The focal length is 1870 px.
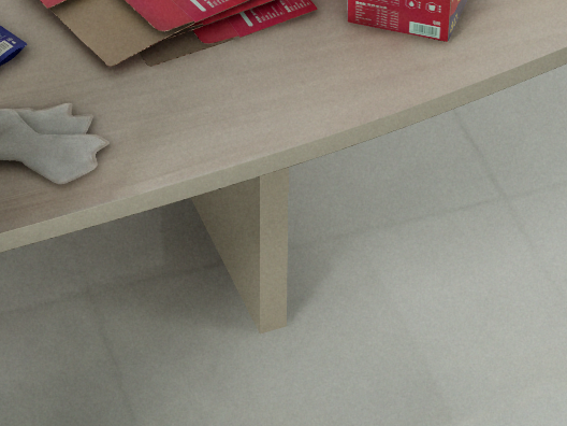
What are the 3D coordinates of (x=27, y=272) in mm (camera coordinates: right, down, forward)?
(-461, 107, 3382)

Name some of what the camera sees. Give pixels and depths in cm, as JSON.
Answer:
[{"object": "grey crumpled cloth", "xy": [41, 151], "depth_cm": 251.5}]

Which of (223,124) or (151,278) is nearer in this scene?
(223,124)

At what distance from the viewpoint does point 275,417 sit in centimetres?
315.3

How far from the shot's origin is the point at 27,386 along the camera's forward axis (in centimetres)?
319.7

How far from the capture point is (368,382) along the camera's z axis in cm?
320.9

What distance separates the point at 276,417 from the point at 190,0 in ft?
2.606

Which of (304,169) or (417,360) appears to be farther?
(304,169)

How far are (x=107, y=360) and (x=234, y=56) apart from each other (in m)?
0.776

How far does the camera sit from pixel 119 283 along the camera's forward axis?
336.5cm

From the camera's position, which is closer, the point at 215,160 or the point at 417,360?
the point at 215,160

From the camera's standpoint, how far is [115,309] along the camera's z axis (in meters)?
3.322

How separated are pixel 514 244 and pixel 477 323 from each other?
20.9 centimetres

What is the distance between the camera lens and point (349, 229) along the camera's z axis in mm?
3464

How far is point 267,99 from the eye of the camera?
2.608 meters

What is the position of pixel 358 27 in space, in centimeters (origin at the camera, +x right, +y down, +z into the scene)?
(10.9, -27.0, 272.0)

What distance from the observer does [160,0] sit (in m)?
2.715

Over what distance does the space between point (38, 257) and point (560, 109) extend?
3.528ft
